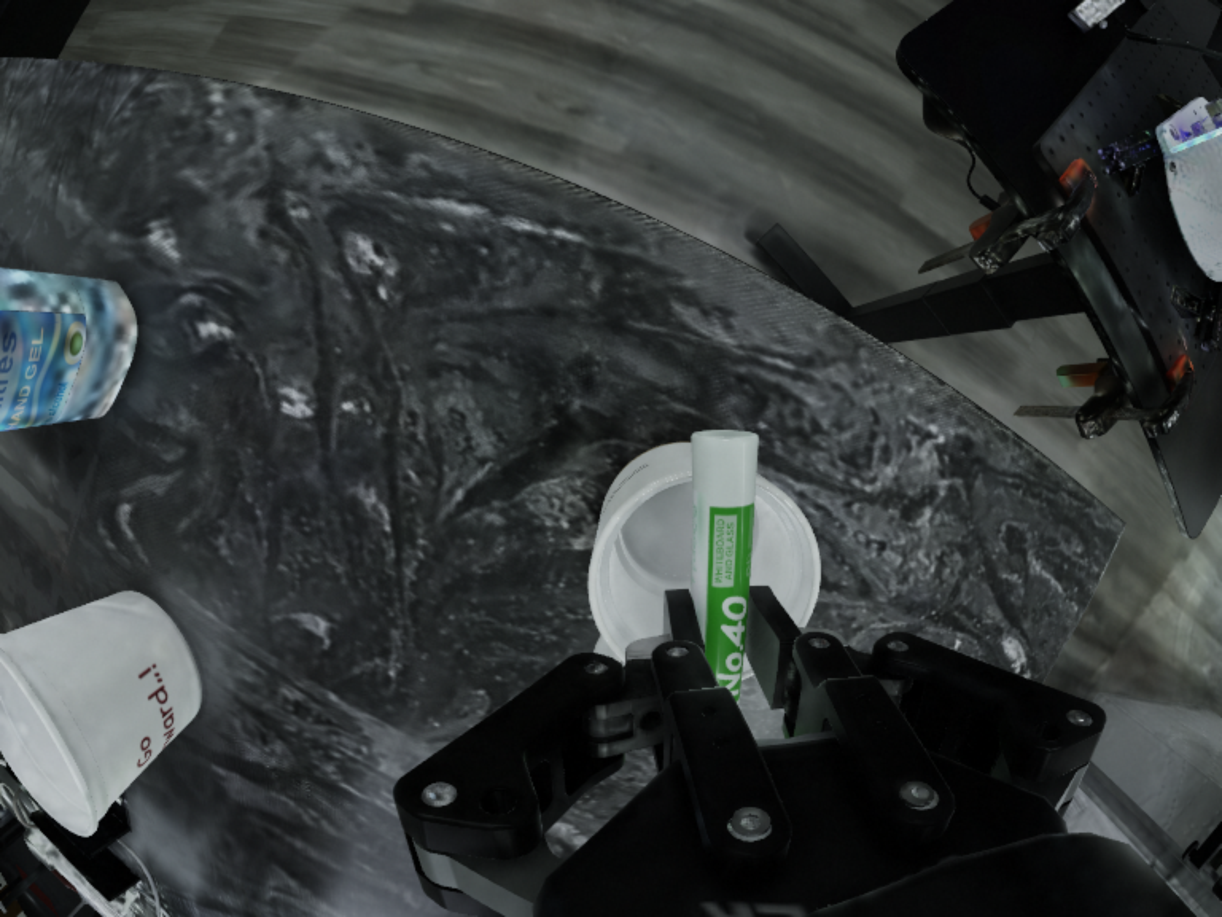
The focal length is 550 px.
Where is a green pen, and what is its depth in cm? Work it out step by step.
Position in the image: (718, 621)
Endpoints: (692, 566), (750, 566)
Span in the image = 750 − 692 = 58 px
Physical span ≈ 1.6 cm
Distance = focal length × physical span / span in the image = 550 × 1.6 / 58 = 15.2 cm
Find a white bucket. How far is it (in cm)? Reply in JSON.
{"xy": [118, 701], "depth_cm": 24.6}
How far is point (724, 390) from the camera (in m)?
0.297
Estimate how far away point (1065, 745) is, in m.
0.065
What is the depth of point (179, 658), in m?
0.322
